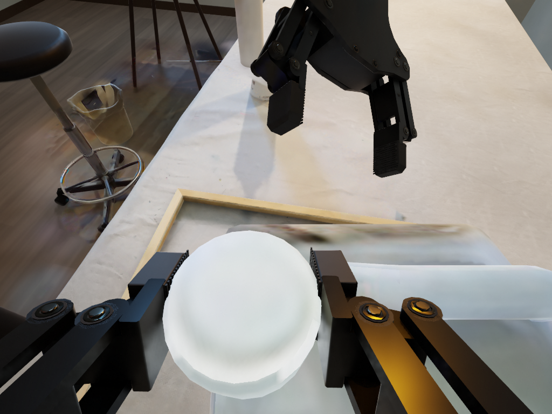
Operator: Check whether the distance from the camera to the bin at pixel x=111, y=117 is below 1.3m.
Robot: No
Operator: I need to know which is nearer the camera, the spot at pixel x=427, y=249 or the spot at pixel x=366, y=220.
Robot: The spot at pixel x=427, y=249
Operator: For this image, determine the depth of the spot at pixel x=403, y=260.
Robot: 0.144m
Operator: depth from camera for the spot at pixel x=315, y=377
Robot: 0.113m
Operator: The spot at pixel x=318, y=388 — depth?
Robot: 0.111m
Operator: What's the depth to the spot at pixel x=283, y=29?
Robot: 0.128m
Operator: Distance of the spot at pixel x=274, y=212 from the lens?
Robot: 0.413m
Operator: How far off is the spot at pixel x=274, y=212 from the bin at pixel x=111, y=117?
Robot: 1.668m
